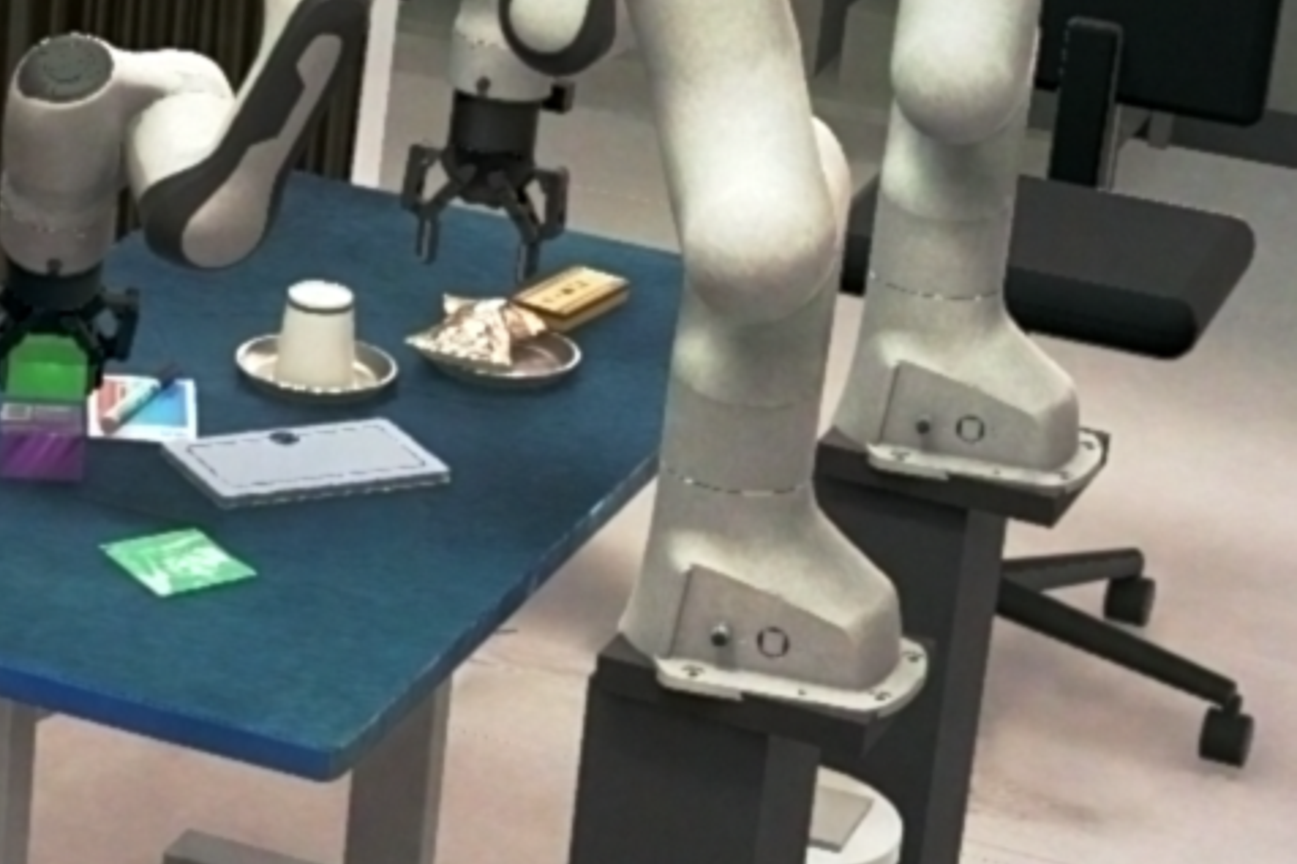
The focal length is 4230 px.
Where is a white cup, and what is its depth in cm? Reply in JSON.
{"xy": [306, 352], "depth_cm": 353.2}
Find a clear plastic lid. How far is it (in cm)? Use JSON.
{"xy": [246, 472], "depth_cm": 335.9}
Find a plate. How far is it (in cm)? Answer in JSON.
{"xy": [262, 352], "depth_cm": 362.4}
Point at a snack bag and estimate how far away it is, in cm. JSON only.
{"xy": [491, 342], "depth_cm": 359.5}
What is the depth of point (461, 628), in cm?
313.1
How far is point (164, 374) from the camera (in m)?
3.531
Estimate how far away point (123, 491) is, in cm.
333.0
